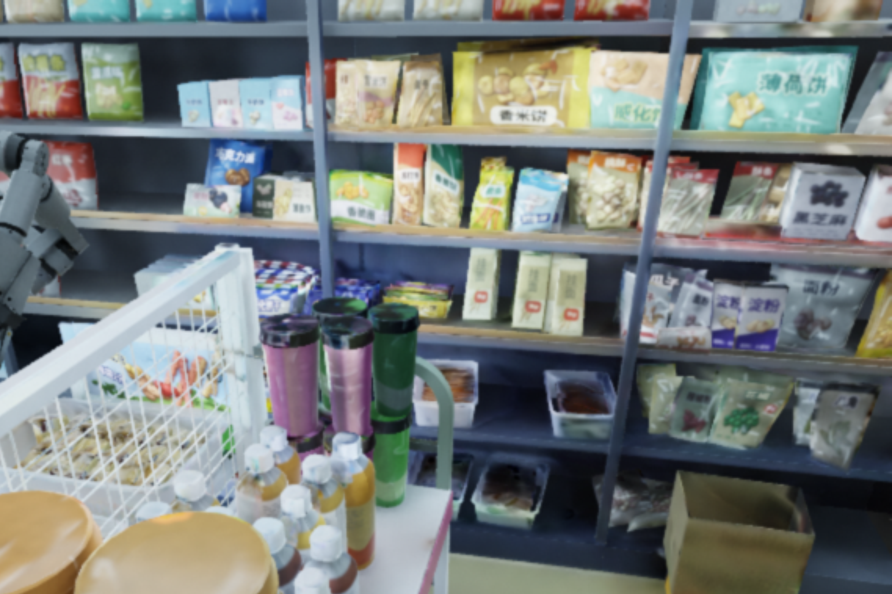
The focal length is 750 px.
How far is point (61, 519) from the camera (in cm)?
35.2
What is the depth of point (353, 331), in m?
0.922
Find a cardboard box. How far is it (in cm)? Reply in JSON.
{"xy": [764, 543], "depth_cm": 206.0}
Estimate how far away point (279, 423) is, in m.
0.995
